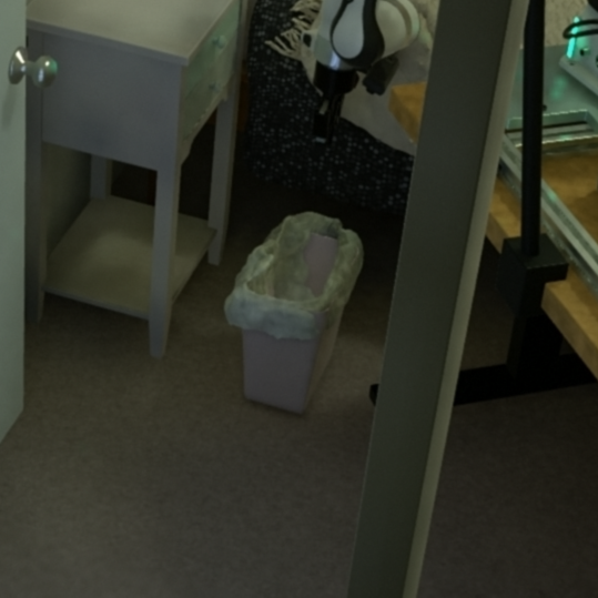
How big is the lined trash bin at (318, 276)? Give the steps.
Physical span ≈ 37.3 cm
Opposite edges: (253, 400), (317, 214)
Apparent span = sqrt((317 - 253)^2 + (400 - 214)^2) = 197 px
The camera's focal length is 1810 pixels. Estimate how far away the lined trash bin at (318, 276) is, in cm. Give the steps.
Depth = focal length * physical span / apparent span = 1810 * 37.3 / 197 = 342.7 cm
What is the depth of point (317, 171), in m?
3.502
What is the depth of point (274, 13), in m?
3.402
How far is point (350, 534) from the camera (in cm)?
317.9
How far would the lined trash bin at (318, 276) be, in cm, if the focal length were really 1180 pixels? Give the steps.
Depth = focal length * physical span / apparent span = 1180 * 37.3 / 197 = 223.4 cm
